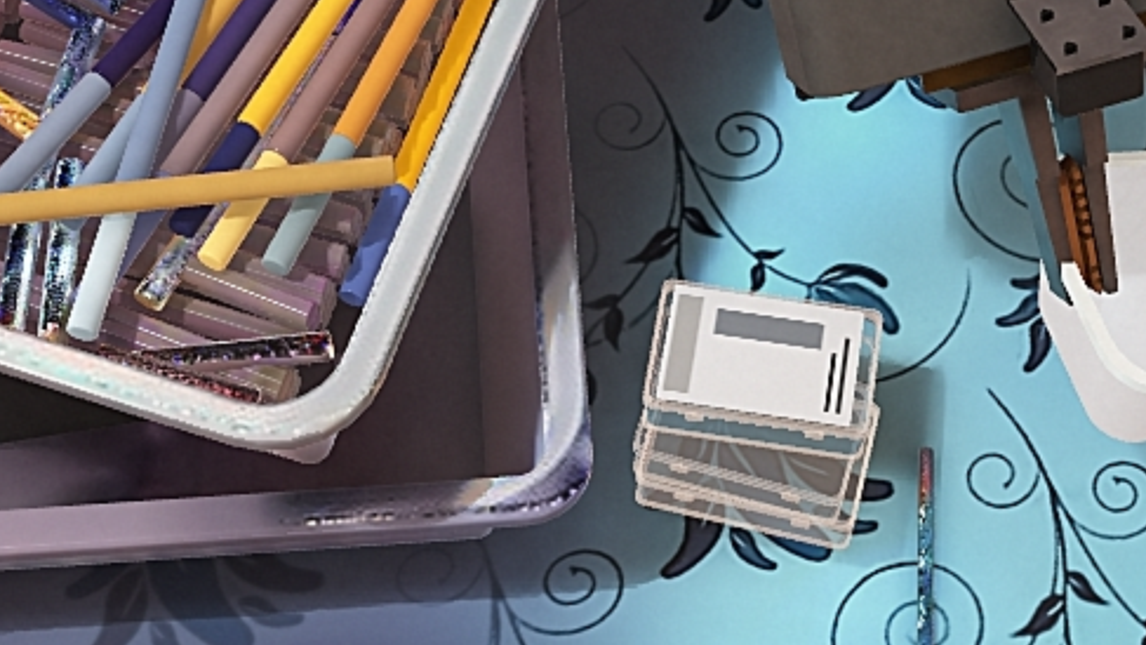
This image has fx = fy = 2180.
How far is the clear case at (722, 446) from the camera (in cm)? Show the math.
Physical size ≈ 6.7 cm
Edge pixels: (647, 429), (863, 478)
Size in the image = √((863 − 647)² + (478 − 429)²) = 221 px
Depth = focal length × physical size ÷ size in the image = 2180 × 6.7 ÷ 221 = 66.1 cm
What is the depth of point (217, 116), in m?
0.609
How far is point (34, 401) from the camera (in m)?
0.657
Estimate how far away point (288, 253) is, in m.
0.594
